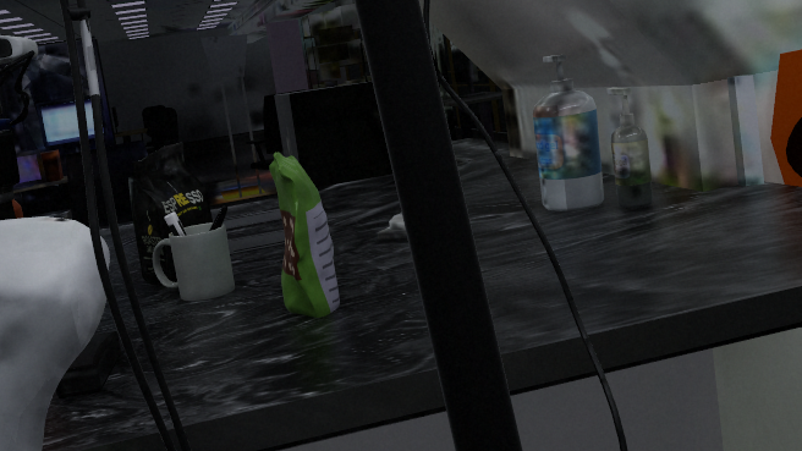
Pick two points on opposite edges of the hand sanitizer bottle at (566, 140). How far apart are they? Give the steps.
Physical span ~ 25.7 cm
Opposite edges: (558, 55), (574, 210)
Apparent span = sqrt((574 - 558)**2 + (210 - 55)**2) = 156 px
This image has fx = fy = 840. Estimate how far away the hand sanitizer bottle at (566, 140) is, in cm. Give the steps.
Distance from the camera = focal length * physical span / apparent span = 840 * 25.7 / 156 = 138.4 cm
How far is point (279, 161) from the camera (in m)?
1.018
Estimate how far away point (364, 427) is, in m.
0.803
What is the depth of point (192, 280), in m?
1.186
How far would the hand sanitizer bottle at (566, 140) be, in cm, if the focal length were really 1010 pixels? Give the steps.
Distance from the camera = focal length * physical span / apparent span = 1010 * 25.7 / 156 = 166.4 cm
